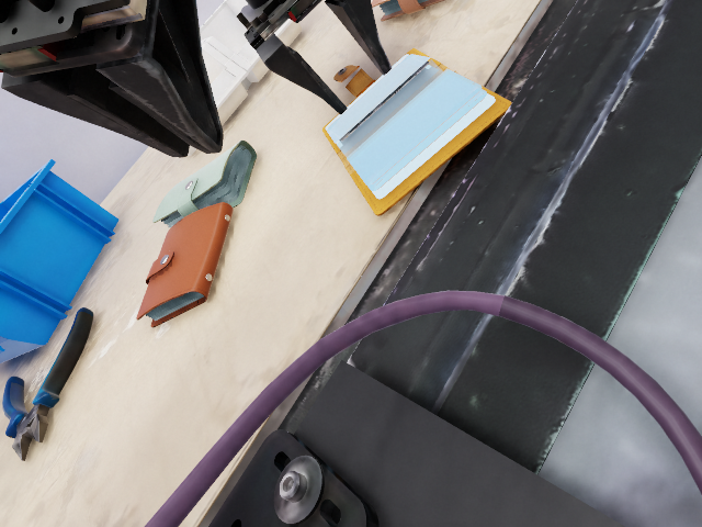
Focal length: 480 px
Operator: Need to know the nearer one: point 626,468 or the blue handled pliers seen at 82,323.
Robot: Point 626,468.
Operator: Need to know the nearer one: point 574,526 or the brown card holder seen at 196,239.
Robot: Point 574,526.
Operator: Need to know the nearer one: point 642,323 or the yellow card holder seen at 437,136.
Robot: Point 642,323.
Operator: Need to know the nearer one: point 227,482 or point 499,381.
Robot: Point 499,381.
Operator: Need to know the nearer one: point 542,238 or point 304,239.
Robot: Point 542,238.
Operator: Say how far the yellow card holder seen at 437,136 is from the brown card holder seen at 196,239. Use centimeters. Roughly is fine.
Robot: 23 centimeters.
